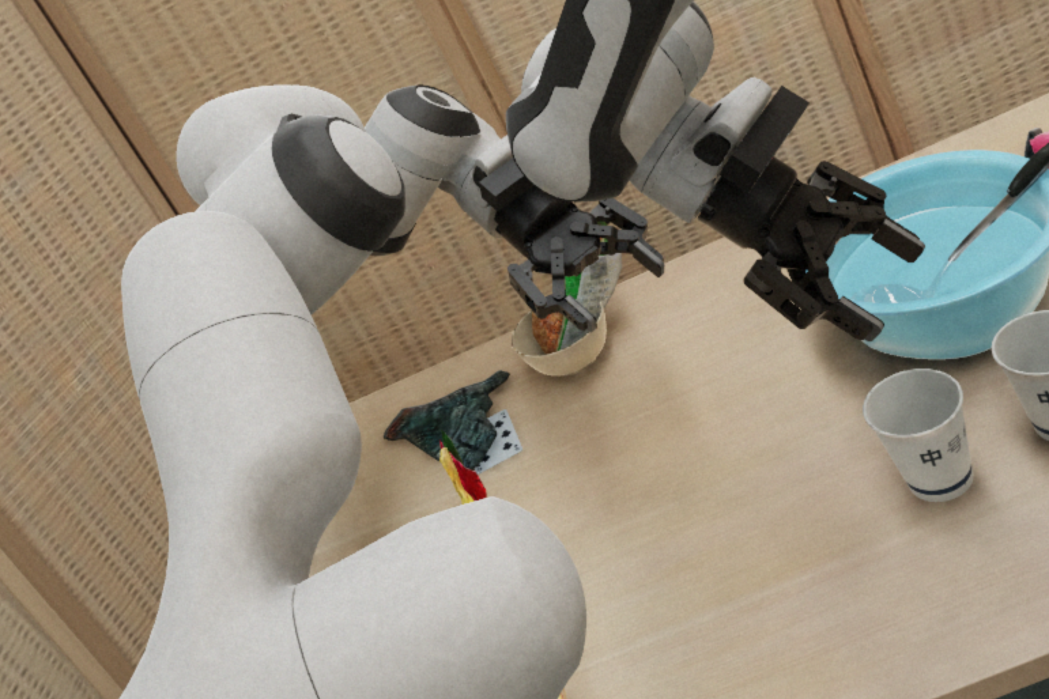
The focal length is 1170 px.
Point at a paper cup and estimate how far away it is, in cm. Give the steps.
Location: (929, 427)
Opposite edges: (908, 370), (925, 500)
Apparent span = sqrt((925 - 908)^2 + (500 - 370)^2) = 131 px
Real span: about 10.7 cm
Distance from the camera = focal length * real span / apparent span = 1170 * 10.7 / 131 = 95.6 cm
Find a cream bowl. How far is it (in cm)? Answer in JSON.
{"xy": [563, 358], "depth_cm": 130.8}
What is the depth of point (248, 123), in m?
0.852
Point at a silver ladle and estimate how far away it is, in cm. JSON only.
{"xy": [1037, 169], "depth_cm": 110.8}
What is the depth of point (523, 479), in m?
1.226
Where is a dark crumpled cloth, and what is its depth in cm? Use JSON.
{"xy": [471, 441], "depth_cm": 129.5}
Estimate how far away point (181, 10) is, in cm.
161.9
